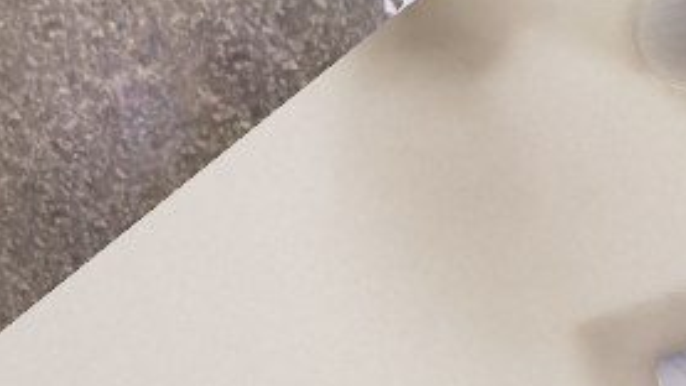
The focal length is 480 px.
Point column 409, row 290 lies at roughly 28.8 cm from the camera.
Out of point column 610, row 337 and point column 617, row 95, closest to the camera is point column 617, row 95.
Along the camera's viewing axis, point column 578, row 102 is 22.2 cm out.
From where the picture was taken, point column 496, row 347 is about 27.9 cm away.
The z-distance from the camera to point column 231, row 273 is 32.8 cm.
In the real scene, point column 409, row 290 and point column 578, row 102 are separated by 14.5 cm, point to point.
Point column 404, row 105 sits 25.5 cm from the camera.
